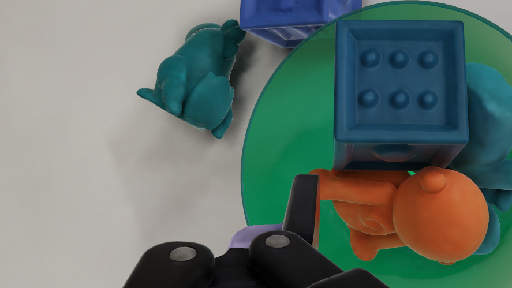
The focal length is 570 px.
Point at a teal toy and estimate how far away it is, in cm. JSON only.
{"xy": [188, 91], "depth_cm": 34.6}
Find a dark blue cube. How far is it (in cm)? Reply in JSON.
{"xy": [391, 70], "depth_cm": 23.9}
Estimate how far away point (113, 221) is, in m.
0.424
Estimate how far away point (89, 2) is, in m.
0.437
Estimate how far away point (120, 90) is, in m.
0.423
